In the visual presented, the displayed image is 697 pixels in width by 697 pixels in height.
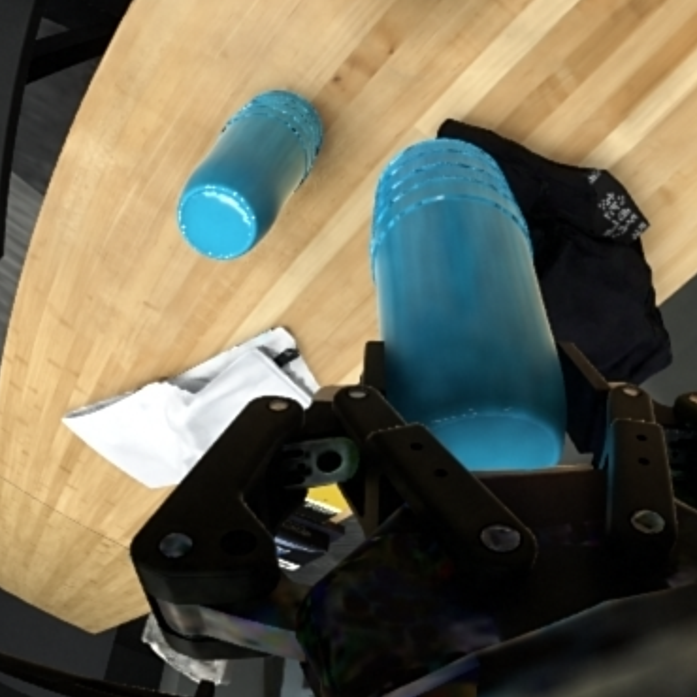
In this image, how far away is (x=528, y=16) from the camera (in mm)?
303

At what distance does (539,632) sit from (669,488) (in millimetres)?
52

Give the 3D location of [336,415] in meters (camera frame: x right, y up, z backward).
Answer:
(-0.003, -0.016, -0.117)

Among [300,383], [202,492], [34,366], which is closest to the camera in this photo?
[202,492]

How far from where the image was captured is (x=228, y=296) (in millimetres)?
513

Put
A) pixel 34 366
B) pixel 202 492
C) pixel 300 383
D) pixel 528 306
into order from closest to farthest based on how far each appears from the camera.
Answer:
pixel 202 492, pixel 528 306, pixel 300 383, pixel 34 366

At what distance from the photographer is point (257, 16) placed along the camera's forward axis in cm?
32.4

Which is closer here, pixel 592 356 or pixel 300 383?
pixel 592 356

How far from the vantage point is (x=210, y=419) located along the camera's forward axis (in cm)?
58.9

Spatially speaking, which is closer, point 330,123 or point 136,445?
point 330,123

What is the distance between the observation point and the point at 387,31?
0.326 m

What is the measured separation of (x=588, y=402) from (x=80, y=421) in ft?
2.336

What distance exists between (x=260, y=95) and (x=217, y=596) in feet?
1.274

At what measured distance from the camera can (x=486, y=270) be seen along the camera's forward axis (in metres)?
0.155

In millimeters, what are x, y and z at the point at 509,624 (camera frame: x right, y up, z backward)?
(21, -39, -60)

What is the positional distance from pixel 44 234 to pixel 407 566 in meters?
0.562

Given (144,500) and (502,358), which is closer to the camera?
(502,358)

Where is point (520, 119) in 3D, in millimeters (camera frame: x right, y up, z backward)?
(142, 187, -362)

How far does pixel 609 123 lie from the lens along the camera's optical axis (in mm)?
352

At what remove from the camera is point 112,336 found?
0.573 m

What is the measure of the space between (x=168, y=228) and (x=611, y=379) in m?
0.447

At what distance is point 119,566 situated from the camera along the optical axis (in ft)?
3.734

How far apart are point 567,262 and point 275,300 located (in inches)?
11.53
